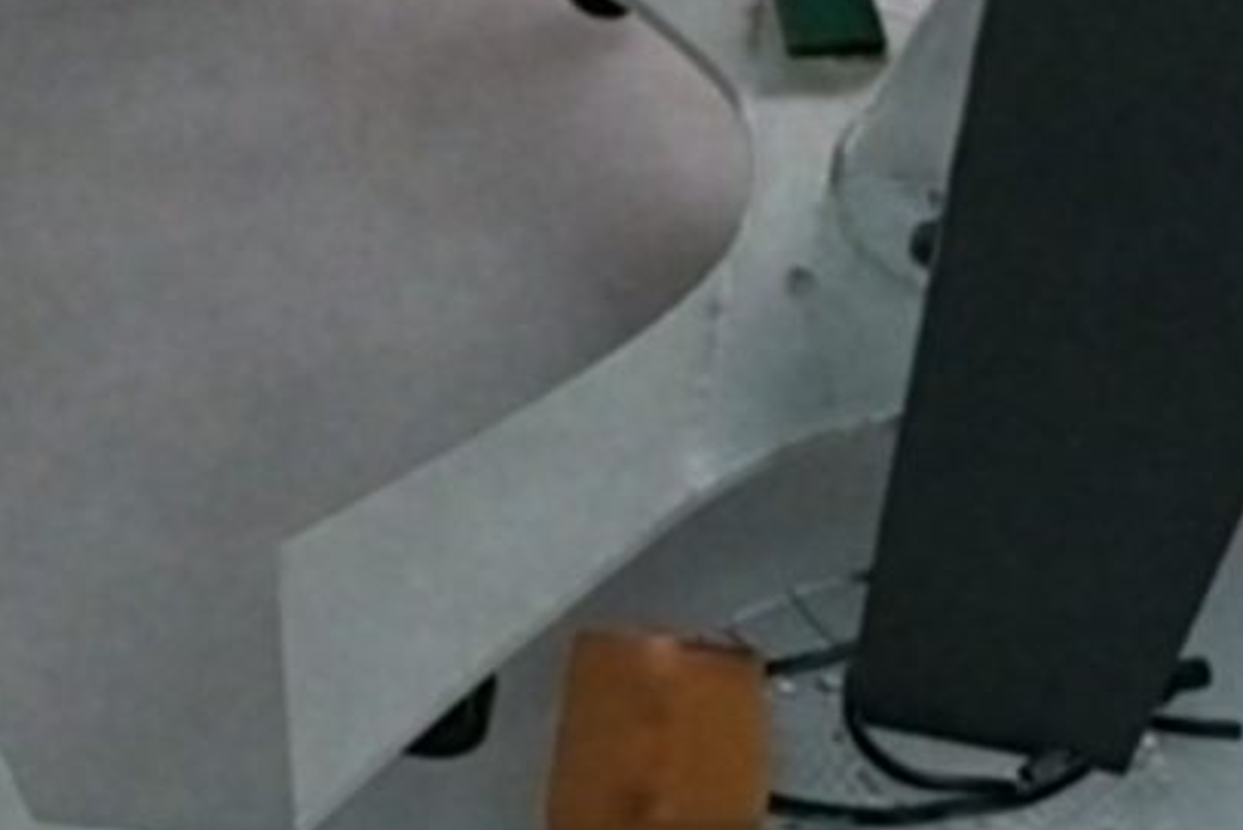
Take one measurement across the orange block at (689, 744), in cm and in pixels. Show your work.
Actual size ≈ 9.8 cm
Edge pixels: (554, 744), (764, 744)
Size in the image = 764 - 554 = 210 px
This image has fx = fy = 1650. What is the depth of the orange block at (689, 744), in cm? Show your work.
Distance from the camera = focal length × actual size / size in the image = 1650 × 9.8 / 210 = 77.0 cm
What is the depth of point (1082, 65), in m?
0.53
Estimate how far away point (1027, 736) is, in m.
0.80
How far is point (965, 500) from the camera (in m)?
0.69
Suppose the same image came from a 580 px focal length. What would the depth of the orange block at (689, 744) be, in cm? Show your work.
Distance from the camera = focal length × actual size / size in the image = 580 × 9.8 / 210 = 27.1 cm
